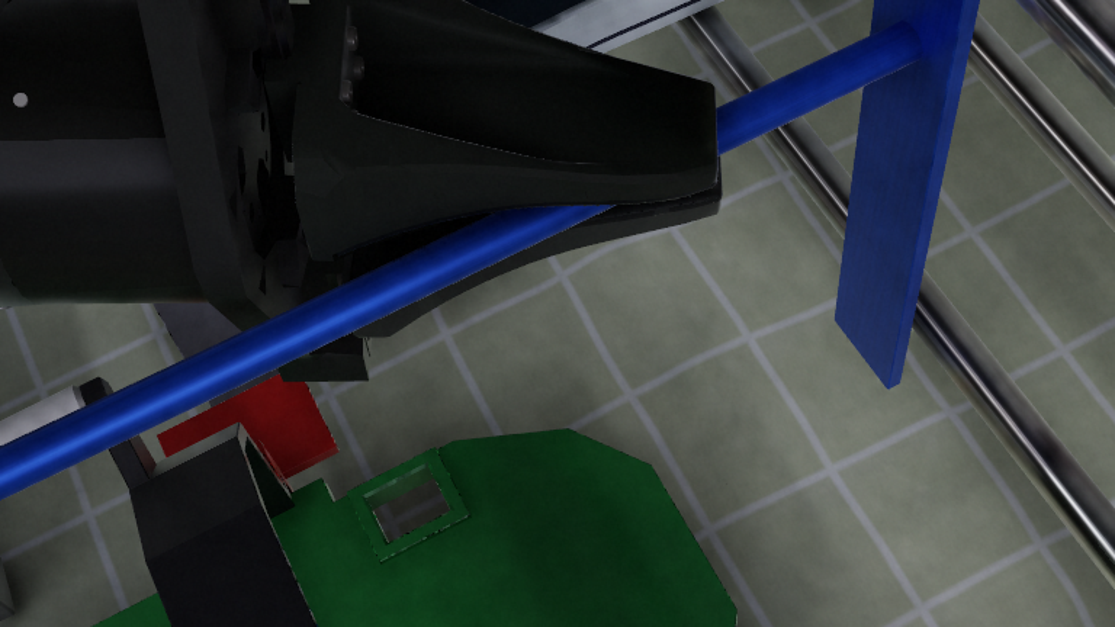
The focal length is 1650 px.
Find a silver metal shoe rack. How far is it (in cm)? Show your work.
Location: (938, 318)
Edge pixels: (1001, 442), (1039, 413)
Size in pixels = √((1039 − 1001)² + (442 − 413)²) = 48 px
Real size ≈ 1.1 cm
Distance from the camera = focal length × real size ÷ size in pixels = 1650 × 1.1 ÷ 48 = 37.8 cm
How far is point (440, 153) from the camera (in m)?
0.275
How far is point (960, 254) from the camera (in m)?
0.495
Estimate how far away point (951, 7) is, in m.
0.290
